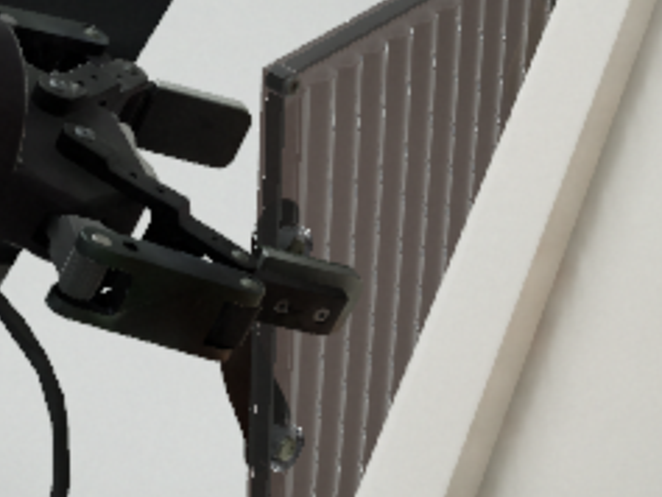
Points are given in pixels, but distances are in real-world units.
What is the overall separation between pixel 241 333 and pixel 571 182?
0.14m

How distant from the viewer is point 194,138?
3.949ft

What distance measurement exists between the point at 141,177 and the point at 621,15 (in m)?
0.15

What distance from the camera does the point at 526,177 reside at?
98.9 cm

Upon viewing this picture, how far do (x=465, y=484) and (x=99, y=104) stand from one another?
1.011 feet

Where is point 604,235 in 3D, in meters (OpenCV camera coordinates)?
(0.070, -0.003, 0.991)

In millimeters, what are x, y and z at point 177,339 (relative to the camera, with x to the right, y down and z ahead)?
(-43, 26, 1094)

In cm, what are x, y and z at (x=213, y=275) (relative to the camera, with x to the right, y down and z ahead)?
(-3.3, 0.7, 109.0)

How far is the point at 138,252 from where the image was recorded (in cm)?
107.9

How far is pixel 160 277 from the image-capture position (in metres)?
1.08

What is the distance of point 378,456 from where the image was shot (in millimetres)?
890

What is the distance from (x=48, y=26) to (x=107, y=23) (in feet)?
6.40

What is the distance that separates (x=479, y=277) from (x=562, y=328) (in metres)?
0.03

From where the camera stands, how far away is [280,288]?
1119 mm

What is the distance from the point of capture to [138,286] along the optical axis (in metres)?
1.08

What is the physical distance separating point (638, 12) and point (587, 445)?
0.19 m

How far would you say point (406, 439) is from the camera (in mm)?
895

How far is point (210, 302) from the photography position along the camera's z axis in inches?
42.93
